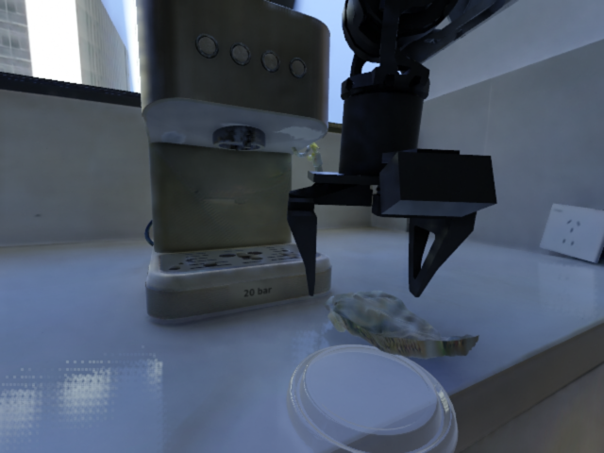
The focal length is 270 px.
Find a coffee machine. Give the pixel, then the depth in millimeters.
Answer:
(210,142), 313 millimeters

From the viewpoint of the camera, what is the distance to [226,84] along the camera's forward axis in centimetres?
23.3

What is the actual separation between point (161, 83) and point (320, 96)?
14.4 cm

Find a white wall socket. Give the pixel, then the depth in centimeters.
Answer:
(568, 223), 48.3 centimeters

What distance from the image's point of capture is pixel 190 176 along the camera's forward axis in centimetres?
32.7

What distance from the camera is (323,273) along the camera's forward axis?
296 mm

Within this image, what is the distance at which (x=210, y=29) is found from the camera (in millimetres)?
223

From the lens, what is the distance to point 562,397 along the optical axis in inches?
10.58

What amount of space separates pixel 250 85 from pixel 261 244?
20.2 cm

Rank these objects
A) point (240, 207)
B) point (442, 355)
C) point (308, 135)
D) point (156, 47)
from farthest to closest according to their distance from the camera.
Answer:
point (240, 207) > point (308, 135) > point (156, 47) > point (442, 355)

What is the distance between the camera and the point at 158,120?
9.80 inches

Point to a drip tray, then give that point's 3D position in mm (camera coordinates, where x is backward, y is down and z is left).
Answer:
[209,257], at (-304, 34, 104)

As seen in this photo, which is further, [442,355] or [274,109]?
[274,109]

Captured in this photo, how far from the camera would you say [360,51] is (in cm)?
21.2

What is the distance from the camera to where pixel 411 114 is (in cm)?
18.2

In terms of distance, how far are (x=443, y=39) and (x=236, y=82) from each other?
0.526 ft

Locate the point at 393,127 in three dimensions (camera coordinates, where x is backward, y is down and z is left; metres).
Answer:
(-0.181, -0.065, -0.060)

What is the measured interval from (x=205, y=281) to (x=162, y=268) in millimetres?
47

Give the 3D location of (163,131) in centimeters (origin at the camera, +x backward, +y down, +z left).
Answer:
(-27.7, -9.7, 14.1)

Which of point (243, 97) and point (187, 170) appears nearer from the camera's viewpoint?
point (243, 97)

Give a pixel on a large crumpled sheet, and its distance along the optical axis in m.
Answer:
(382,325), 0.172 m
